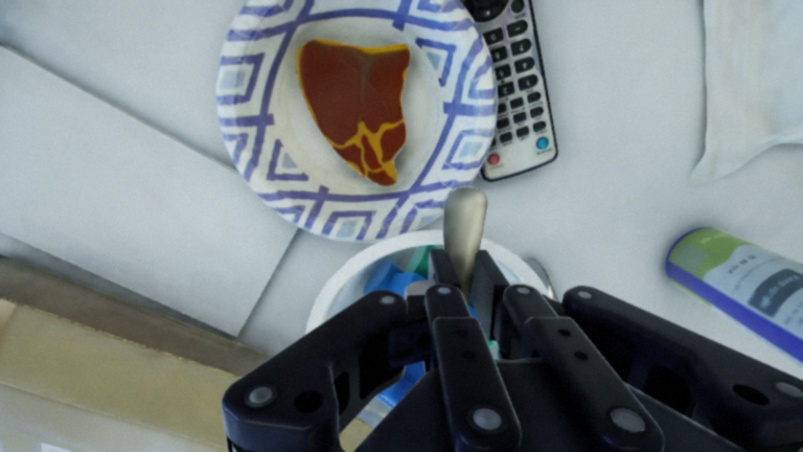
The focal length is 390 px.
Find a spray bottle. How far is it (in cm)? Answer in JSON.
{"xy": [720, 281], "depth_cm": 24.3}
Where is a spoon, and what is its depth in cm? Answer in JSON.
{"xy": [472, 216], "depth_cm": 15.4}
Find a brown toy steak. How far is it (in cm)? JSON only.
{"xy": [373, 84], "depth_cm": 22.3}
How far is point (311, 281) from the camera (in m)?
0.283
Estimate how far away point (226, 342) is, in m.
0.290
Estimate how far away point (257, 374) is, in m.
0.085
